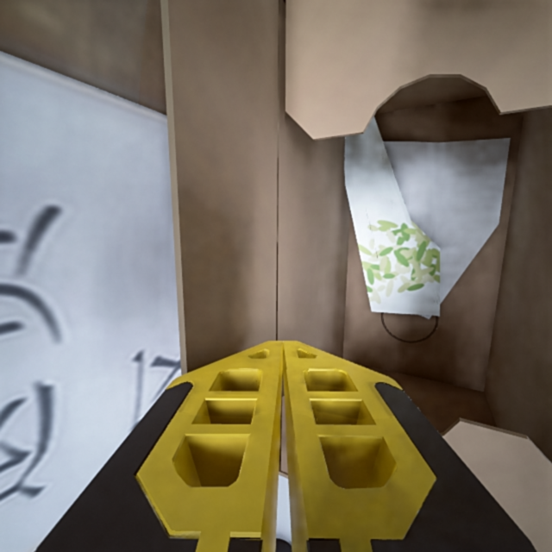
1. How far away does the white paper at column 448, row 205 sit from the point where this was shot?
about 20.0 cm
2. What's the distance to the point at column 443, row 236 from the camera position?
about 20.4 cm
3. Distance from camera: which is greater, the point at column 542, row 17 or the point at column 74, row 253?
the point at column 74, row 253
4. The point at column 182, row 256 is how far from the camera?
about 7.2 cm
5. how much further is the point at column 461, row 100 than the point at column 86, row 290 from the cam
about 7.1 cm
